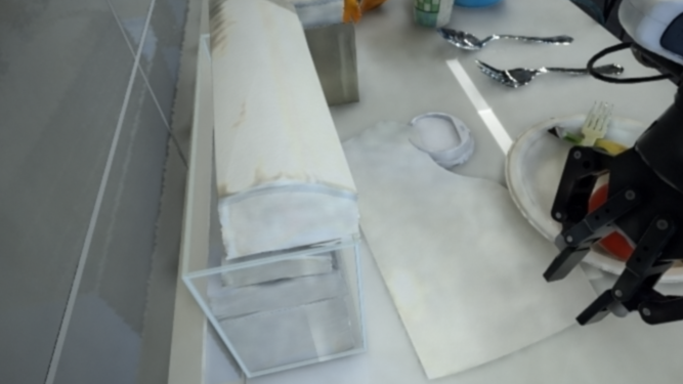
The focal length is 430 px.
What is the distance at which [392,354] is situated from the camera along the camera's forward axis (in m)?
0.35

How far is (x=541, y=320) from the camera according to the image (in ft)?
1.16

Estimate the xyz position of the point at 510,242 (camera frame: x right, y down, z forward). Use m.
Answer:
(0.165, 0.049, 0.408)

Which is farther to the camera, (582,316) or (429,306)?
(429,306)

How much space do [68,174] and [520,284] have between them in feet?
1.14

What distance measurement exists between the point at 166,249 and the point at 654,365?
1.227 ft

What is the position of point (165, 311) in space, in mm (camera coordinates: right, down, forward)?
(-103, 71, 259)

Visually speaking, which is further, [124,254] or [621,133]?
[621,133]

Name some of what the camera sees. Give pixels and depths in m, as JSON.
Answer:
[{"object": "silver fork", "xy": [513, 80], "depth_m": 0.589}, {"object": "small cup lid", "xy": [443, 140], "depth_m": 0.499}, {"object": "paper towel holder", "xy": [282, 334], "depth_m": 0.301}]

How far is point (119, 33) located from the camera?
26.9 cm

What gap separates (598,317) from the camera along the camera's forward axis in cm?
30.5

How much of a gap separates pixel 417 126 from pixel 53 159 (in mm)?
403

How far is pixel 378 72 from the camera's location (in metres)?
0.63

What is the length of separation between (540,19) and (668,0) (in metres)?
0.59

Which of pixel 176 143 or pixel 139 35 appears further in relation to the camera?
pixel 176 143

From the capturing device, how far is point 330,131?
25.3cm

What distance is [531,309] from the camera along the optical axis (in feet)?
1.18

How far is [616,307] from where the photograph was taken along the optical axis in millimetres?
282
